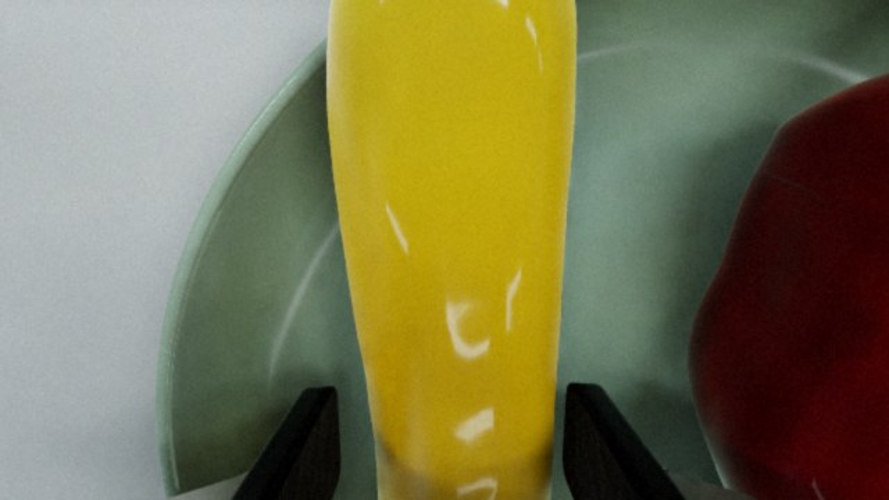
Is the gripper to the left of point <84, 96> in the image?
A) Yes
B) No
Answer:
B
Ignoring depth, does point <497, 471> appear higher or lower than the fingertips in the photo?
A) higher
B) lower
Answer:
B
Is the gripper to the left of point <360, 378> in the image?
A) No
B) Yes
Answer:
A
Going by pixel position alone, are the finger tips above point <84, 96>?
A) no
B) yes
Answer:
A
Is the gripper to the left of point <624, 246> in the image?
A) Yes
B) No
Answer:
A
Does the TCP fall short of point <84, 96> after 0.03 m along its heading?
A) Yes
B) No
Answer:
B
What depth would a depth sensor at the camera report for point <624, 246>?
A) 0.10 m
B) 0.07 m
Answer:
A
